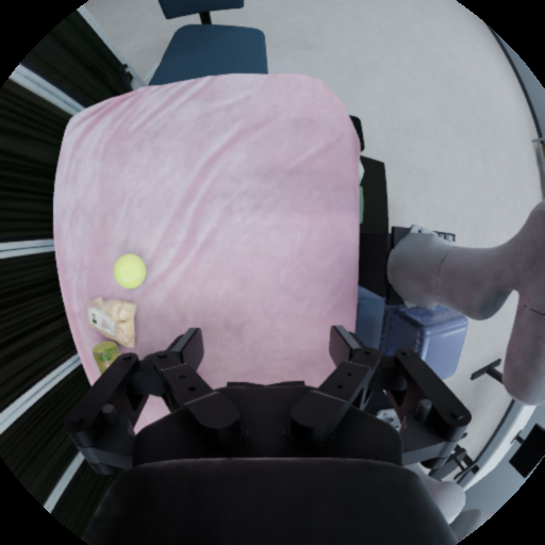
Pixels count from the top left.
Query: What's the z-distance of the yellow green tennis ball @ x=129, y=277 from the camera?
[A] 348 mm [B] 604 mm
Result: [A]
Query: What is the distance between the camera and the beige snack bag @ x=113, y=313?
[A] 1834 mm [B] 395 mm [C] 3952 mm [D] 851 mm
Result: [B]
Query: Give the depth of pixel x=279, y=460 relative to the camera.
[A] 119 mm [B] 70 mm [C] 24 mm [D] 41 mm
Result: [C]
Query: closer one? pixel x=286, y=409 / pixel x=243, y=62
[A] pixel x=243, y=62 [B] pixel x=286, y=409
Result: [B]
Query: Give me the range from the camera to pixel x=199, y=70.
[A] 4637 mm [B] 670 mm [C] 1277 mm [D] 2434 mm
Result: [B]
